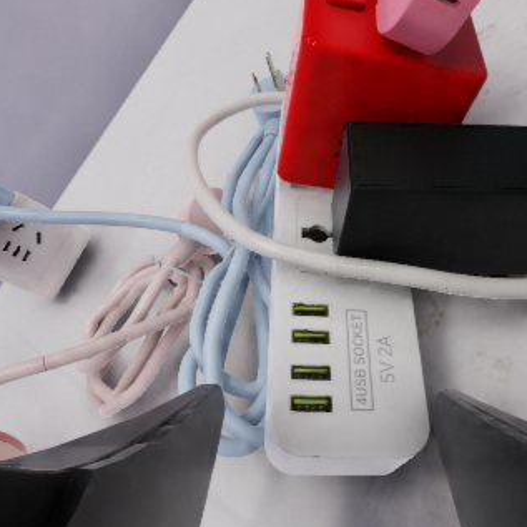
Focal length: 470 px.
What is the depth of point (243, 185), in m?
0.240
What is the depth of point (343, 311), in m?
0.160
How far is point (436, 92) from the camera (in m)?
0.147
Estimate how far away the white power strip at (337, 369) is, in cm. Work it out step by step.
Physical span ≈ 5.0 cm
Opposite edges: (268, 366), (422, 373)
Span in the image = √((422 - 268)² + (373 - 366)²) = 154 px
Distance = focal length · physical span / span in the image = 470 · 5.0 / 154 = 15.3 cm
